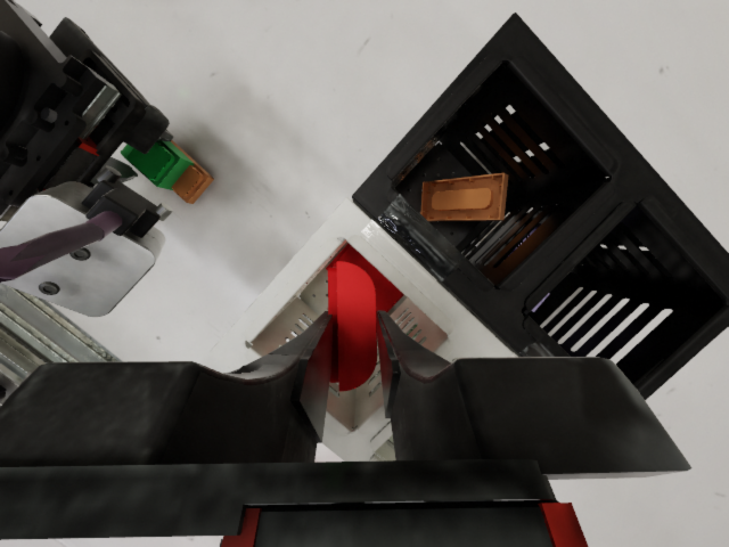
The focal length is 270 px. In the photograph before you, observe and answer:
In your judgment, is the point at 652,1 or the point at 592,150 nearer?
the point at 592,150

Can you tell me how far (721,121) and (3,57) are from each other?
49.8 centimetres

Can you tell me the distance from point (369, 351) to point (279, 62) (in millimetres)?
260

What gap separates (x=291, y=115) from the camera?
247 millimetres

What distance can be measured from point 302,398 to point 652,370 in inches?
7.29

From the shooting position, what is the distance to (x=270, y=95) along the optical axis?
245 mm

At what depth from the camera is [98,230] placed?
9.0 centimetres

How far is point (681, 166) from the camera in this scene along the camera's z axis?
0.843 ft

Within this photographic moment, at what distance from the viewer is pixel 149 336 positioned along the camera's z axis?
0.909 feet

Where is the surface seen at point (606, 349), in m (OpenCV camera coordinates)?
(0.153, 0.048, 0.173)

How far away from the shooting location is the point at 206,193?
257mm

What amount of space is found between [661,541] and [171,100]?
0.702 metres

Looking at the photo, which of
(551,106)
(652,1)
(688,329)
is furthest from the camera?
(652,1)

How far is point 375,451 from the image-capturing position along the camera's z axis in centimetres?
15.2

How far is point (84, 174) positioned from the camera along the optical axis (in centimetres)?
13.1

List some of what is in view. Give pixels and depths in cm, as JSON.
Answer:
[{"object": "red rounded toy brick", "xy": [358, 324], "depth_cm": 13.4}, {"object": "orange toy brick", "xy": [195, 174], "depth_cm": 24.0}]

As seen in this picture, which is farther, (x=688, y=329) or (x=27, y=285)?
(x=688, y=329)

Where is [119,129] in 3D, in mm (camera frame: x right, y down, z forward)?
(-114, -67, 127)
